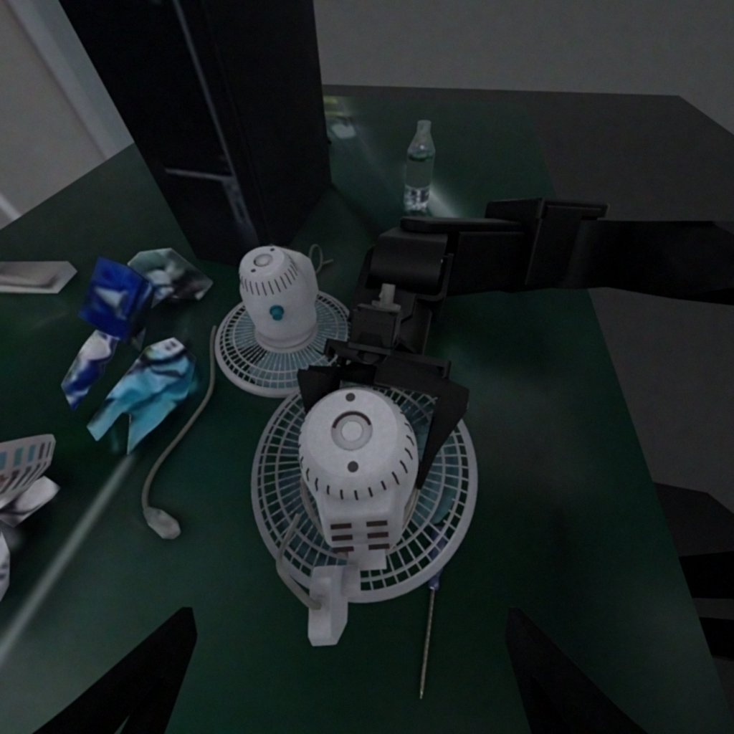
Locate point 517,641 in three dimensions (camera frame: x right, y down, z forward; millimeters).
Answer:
(44, 81, 89)

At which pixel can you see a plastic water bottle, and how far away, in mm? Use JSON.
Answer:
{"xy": [423, 173], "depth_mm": 703}

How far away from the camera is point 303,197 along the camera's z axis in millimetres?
722

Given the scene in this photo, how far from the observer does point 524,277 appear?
359mm

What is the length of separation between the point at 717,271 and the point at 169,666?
0.53 metres

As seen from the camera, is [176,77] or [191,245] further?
[191,245]

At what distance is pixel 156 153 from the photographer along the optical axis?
0.50 m

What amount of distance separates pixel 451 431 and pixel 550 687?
0.15m

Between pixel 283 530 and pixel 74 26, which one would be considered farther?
pixel 74 26

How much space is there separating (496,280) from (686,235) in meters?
0.22

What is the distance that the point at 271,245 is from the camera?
24.28 inches

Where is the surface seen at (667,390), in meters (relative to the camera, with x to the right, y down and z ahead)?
(1.309, 0.101, 1.312)

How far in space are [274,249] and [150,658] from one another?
0.40m

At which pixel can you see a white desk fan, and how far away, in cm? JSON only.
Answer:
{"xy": [358, 499], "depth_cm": 17.3}

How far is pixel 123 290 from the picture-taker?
1.630ft

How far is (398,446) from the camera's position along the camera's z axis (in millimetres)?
173

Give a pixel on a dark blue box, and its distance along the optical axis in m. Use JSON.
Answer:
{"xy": [118, 285], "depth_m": 0.495}

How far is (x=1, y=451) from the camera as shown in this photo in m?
0.27

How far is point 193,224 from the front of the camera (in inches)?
23.40

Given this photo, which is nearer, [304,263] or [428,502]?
[428,502]
